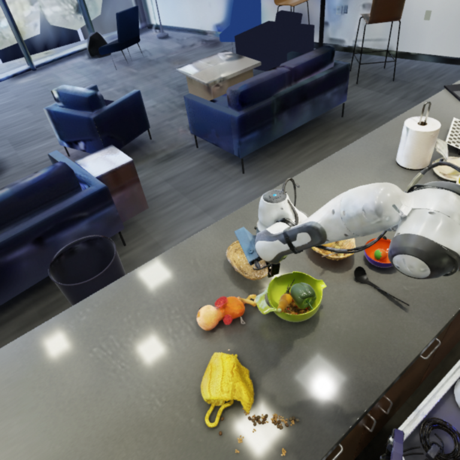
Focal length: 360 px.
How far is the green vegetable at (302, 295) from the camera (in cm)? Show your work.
Physical size ≈ 8.8 cm
Edges: (301, 308), (304, 283)
Size in pixels = √((304 - 301)² + (308 - 283)²) = 25 px
Depth = focal length × physical size / size in pixels = 360 × 8.8 / 25 = 126.7 cm
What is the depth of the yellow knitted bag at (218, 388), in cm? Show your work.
Physical size ≈ 15.4 cm
Edges: (200, 391), (252, 384)
Size in pixels = √((252 - 200)² + (391 - 384)²) = 52 px
Depth = focal length × physical size / size in pixels = 360 × 15.4 / 52 = 106.6 cm
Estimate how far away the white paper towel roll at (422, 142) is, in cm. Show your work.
Physical size ≈ 23.6 cm
Edges: (399, 142), (446, 142)
Size in pixels = 446 - 399 = 47 px
Depth = focal length × physical size / size in pixels = 360 × 23.6 / 47 = 180.8 cm
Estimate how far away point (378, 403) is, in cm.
127.3
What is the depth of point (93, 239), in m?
2.074
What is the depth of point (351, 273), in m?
1.381
